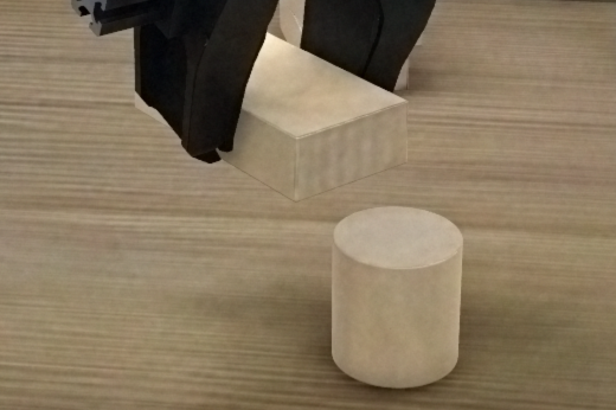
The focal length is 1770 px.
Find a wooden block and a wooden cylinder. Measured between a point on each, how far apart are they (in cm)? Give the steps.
Wooden block: pixel (355, 130), depth ≈ 36.1 cm
Wooden cylinder: pixel (411, 282), depth ≈ 37.4 cm
Offset across the image ≈ 3.4 cm
Depth offset = 37.4 - 36.1 = 1.3 cm
Distance = sqrt(offset across the image^2 + depth offset^2) = sqrt(3.4^2 + 1.3^2) = 3.6 cm
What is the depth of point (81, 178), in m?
0.48
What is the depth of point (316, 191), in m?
0.36
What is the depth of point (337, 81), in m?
0.38
